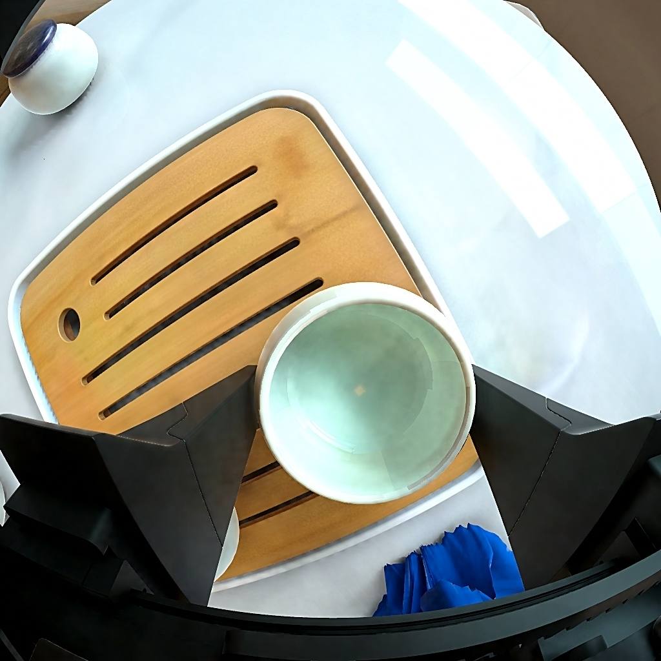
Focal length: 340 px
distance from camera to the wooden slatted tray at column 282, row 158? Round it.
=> Estimated at 5 inches.
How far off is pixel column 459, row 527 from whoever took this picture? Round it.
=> Estimated at 6 inches.
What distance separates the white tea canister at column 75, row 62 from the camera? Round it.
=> Close to 5 inches.
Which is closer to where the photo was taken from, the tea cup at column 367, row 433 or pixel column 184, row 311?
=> The tea cup at column 367, row 433 is the nearer one.
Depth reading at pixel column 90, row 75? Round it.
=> Approximately 6 inches.
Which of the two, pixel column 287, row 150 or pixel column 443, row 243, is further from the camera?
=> Pixel column 443, row 243 is further.
